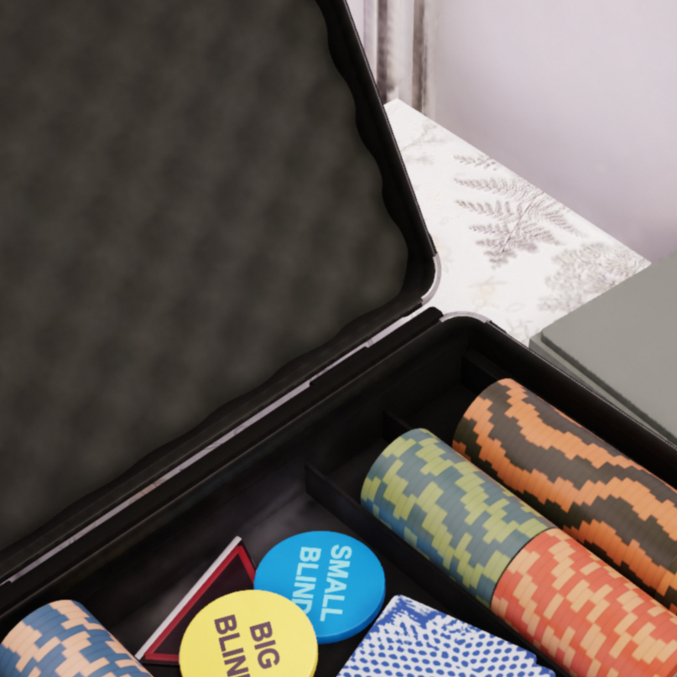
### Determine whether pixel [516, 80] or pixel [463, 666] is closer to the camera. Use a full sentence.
In the comparison between pixel [516, 80] and pixel [463, 666], the closer to the camera is pixel [463, 666].

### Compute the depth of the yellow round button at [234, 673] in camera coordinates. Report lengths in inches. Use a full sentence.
By my estimate, the yellow round button at [234, 673] is 20.0 inches from the camera.

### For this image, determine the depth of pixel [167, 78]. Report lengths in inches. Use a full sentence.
Pixel [167, 78] lies at roughly 21.3 inches from the camera.

